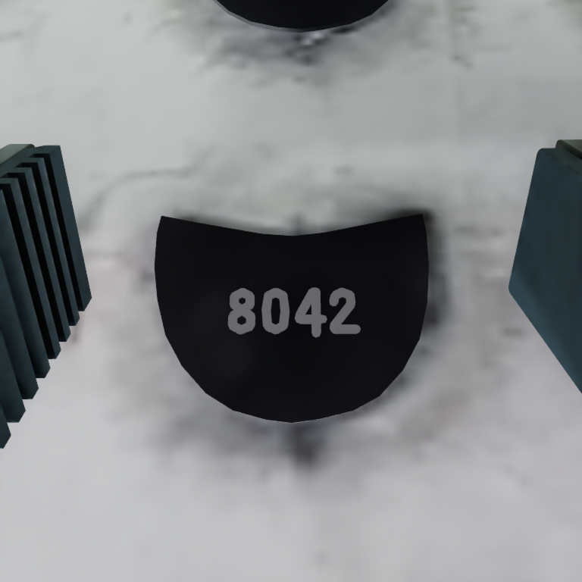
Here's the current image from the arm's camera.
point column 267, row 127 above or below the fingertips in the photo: above
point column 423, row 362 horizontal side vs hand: right
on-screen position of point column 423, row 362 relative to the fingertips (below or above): below
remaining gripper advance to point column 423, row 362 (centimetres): 1
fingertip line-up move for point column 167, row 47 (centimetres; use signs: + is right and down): [-3, -2]
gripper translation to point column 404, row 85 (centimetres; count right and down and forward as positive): [3, -1, 5]
